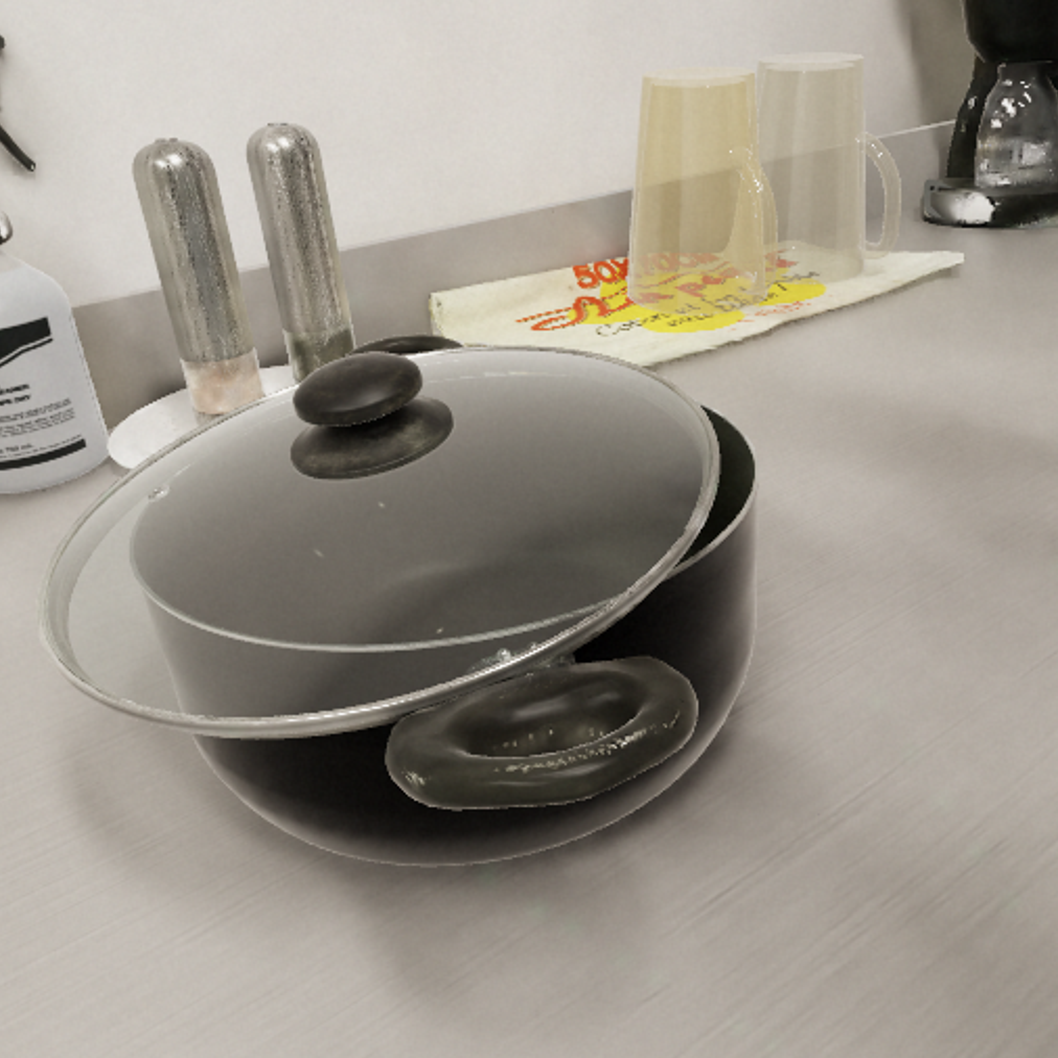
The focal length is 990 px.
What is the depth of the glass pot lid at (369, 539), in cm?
32.7
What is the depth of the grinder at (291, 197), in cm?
66.9
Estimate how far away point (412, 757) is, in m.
0.237
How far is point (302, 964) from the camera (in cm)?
31.2
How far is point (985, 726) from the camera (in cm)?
38.5
